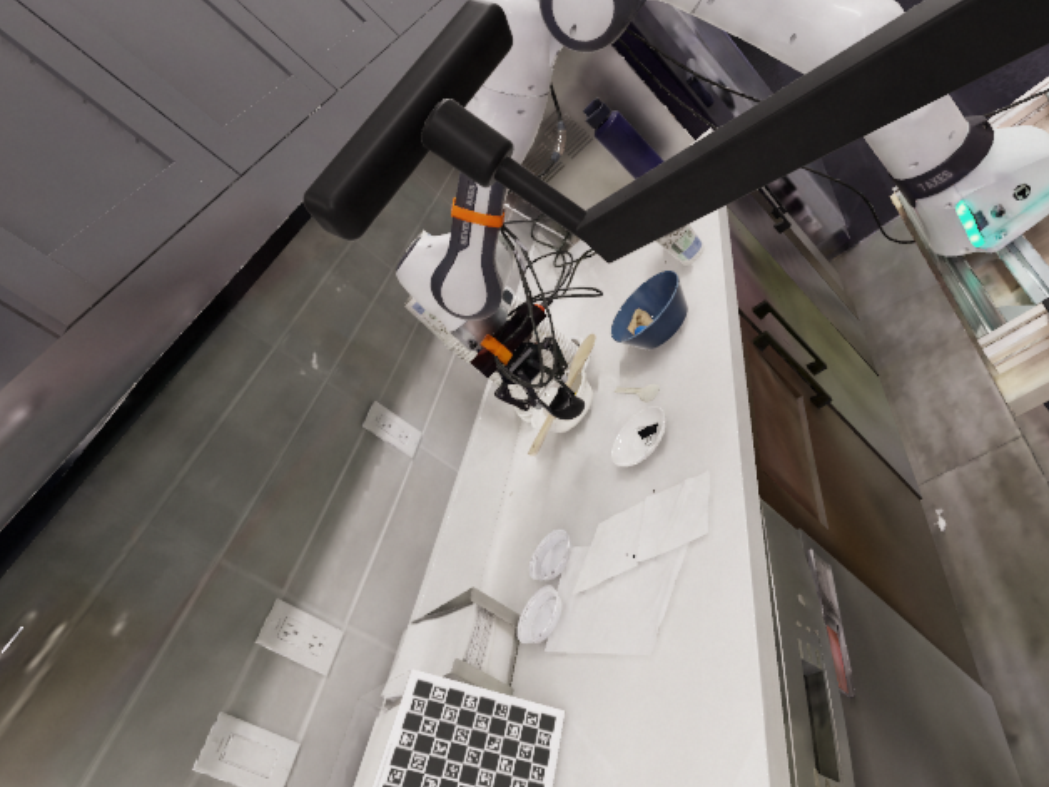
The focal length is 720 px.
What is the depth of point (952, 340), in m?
2.054
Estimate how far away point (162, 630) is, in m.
0.919
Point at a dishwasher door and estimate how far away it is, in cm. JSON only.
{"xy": [926, 747], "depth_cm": 96.9}
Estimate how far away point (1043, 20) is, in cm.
24.2
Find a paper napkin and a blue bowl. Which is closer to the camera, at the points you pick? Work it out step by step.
Paper napkin: at (605, 612), depth ≈ 100.4 cm
Blue bowl: at (667, 296), depth ≈ 145.4 cm
Compare the depths: 100.4 < 145.4
Answer: paper napkin
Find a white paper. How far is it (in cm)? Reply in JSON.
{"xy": [662, 527], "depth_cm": 102.1}
